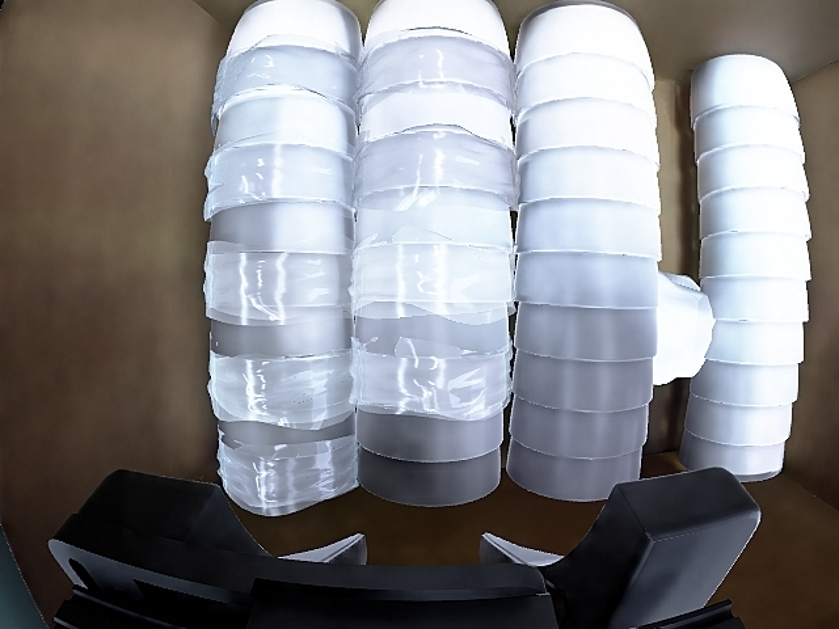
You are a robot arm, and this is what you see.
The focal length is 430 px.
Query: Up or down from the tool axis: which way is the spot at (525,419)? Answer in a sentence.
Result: Shift down.
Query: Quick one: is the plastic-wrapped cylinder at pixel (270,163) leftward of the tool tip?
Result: yes
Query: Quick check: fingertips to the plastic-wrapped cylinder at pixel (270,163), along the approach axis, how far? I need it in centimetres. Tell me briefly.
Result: Roughly 16.0 cm ahead of the tips.
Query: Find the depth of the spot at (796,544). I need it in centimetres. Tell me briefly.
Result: Roughly 20.7 cm.
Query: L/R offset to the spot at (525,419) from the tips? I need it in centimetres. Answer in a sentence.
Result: It's 7.6 cm right.
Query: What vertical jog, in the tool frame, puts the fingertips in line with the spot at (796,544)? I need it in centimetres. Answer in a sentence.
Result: It's 11.0 cm down in the gripper's frame.
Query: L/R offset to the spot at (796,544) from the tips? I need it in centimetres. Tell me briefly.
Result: Maybe 29.4 cm right.
